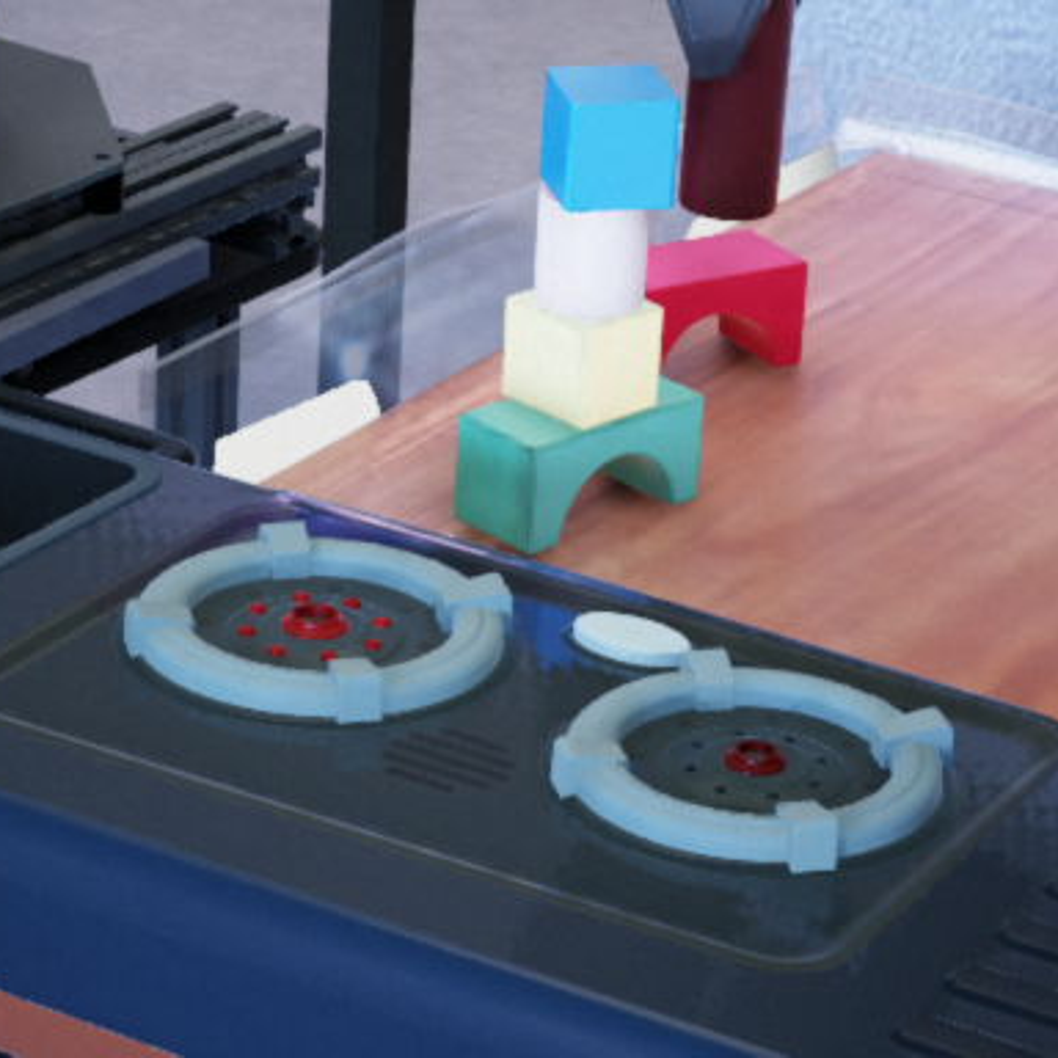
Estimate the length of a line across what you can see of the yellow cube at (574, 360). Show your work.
Real span ≈ 4.0 cm
Endpoints: (504, 356), (658, 366)
Span in the image = √((658 - 504)² + (366 - 356)²) = 154 px
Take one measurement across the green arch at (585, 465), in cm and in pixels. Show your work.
Real span ≈ 6.8 cm
Endpoints: (454, 486), (699, 448)
Span in the image = √((699 - 454)² + (486 - 448)²) = 248 px
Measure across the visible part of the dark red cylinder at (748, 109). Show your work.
Real span ≈ 2.7 cm
Endpoints: (686, 104), (785, 113)
Span in the image = √((785 - 686)² + (113 - 104)²) = 99 px
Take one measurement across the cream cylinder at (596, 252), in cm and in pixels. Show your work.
Real span ≈ 2.8 cm
Endpoints: (537, 248), (647, 256)
Span in the image = √((647 - 537)² + (256 - 248)²) = 110 px
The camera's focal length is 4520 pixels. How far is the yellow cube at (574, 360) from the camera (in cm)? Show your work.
Distance = focal length × real span / span in the image = 4520 × 4.0 / 154 = 117.4 cm
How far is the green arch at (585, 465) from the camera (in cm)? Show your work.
Distance = focal length × real span / span in the image = 4520 × 6.8 / 248 = 123.9 cm
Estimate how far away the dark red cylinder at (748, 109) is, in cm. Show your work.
Distance = focal length × real span / span in the image = 4520 × 2.7 / 99 = 123.3 cm
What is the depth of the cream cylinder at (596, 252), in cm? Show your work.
Distance = focal length × real span / span in the image = 4520 × 2.8 / 110 = 115.1 cm
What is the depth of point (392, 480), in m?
1.206
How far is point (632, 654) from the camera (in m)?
1.019
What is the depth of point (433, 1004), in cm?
89.2
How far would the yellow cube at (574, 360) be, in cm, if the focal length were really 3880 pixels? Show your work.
Distance = focal length × real span / span in the image = 3880 × 4.0 / 154 = 100.8 cm
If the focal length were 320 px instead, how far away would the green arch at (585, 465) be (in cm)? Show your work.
Distance = focal length × real span / span in the image = 320 × 6.8 / 248 = 8.8 cm
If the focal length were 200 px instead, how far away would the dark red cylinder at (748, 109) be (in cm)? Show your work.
Distance = focal length × real span / span in the image = 200 × 2.7 / 99 = 5.5 cm
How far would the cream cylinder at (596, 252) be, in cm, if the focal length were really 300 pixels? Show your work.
Distance = focal length × real span / span in the image = 300 × 2.8 / 110 = 7.6 cm
